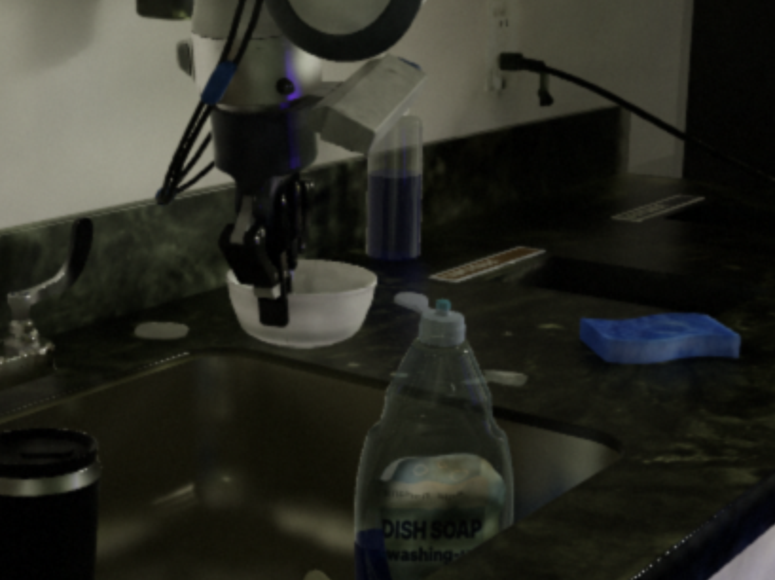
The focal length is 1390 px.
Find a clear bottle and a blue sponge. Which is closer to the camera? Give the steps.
Clear bottle: at (387, 181), depth ≈ 146.2 cm
Blue sponge: at (677, 332), depth ≈ 113.8 cm
Compare the depths: 113.8 < 146.2
Answer: blue sponge
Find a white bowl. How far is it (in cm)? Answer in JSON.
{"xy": [326, 311], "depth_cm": 104.3}
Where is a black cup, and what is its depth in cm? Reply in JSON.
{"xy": [33, 516], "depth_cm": 87.7}
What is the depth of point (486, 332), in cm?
121.5
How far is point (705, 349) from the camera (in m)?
1.14
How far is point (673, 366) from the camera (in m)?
1.11
